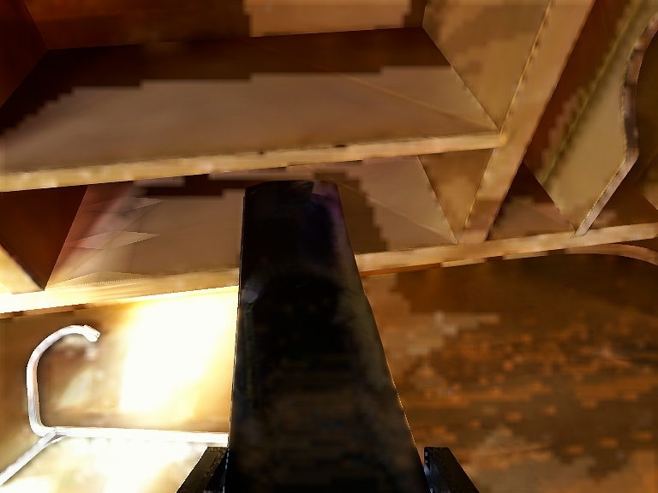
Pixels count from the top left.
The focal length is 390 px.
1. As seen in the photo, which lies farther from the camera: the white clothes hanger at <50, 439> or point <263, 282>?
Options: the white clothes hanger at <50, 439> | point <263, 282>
the white clothes hanger at <50, 439>
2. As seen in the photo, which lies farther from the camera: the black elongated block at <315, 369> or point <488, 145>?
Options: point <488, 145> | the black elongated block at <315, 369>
point <488, 145>
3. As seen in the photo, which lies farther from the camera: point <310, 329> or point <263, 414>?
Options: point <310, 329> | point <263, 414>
point <310, 329>
